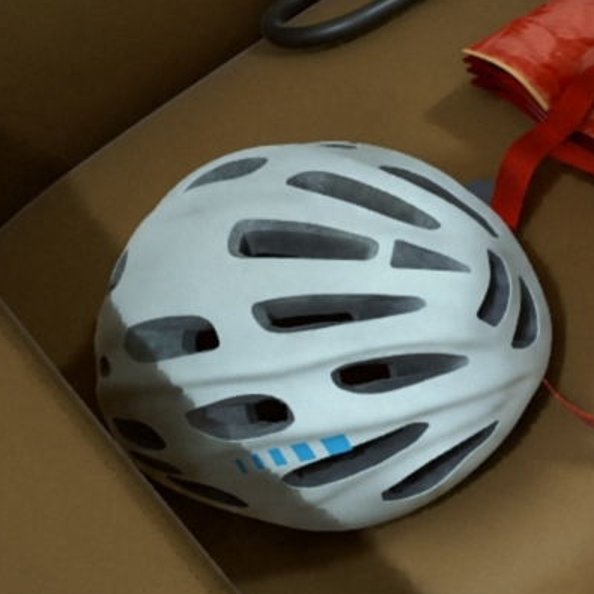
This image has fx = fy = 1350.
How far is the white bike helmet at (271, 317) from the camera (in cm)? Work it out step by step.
True size ~ 21.9 cm
Endpoints: (114, 268), (529, 399)
Size in pixels = sqrt((529 - 114)**2 + (399 - 268)**2) = 435 px
Distance = focal length * true size / size in pixels = 1350 * 21.9 / 435 = 68.0 cm
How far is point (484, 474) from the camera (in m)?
0.711
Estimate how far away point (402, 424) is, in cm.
63.6
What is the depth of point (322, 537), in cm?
70.5
